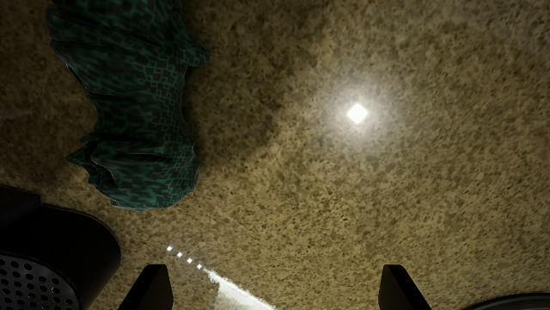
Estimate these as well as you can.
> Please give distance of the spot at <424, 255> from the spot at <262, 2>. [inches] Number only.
11.2
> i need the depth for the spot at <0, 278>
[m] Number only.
0.181
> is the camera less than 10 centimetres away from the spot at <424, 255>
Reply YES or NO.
NO
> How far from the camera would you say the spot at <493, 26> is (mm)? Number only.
176
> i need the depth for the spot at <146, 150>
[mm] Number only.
150
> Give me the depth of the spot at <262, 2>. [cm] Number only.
16.9
